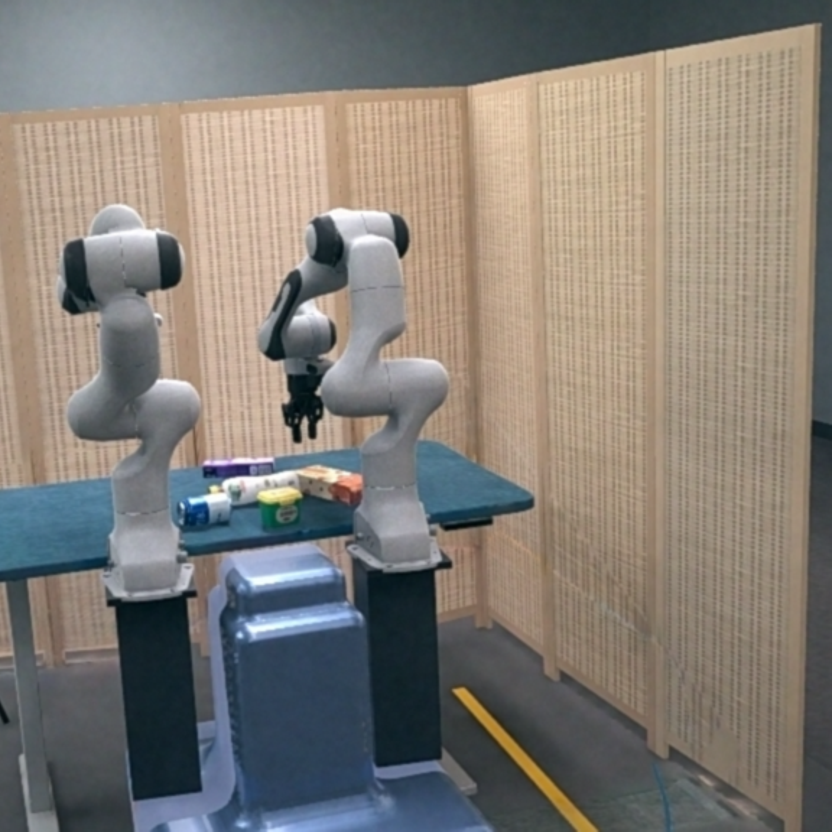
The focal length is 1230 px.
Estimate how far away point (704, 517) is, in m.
2.87
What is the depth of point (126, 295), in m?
2.16
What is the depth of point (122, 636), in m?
2.40
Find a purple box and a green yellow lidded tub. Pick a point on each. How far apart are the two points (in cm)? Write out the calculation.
Purple box: pixel (260, 467), depth ≈ 320.9 cm
Green yellow lidded tub: pixel (283, 509), depth ≈ 273.2 cm
Offset across the image ≈ 9.3 cm
Depth offset = 320.9 - 273.2 = 47.7 cm
Straight-line distance = √(offset across the image² + depth offset²) = √(9.3² + 47.7²) = 48.6 cm
